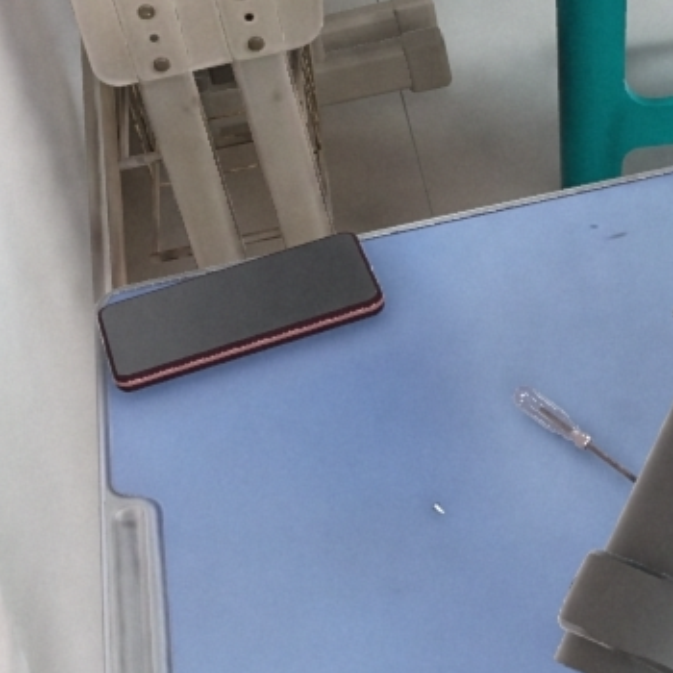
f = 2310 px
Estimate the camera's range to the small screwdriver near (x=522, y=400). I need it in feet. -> 4.1 feet
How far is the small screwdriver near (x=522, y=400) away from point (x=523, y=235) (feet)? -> 0.5 feet
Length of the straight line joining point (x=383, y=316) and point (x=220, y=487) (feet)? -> 0.5 feet
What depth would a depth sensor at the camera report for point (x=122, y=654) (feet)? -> 3.9 feet
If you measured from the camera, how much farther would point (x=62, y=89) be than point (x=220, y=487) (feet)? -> 4.1 feet
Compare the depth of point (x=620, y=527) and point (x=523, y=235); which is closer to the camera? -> Point (x=620, y=527)
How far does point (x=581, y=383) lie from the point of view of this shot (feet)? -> 4.2 feet
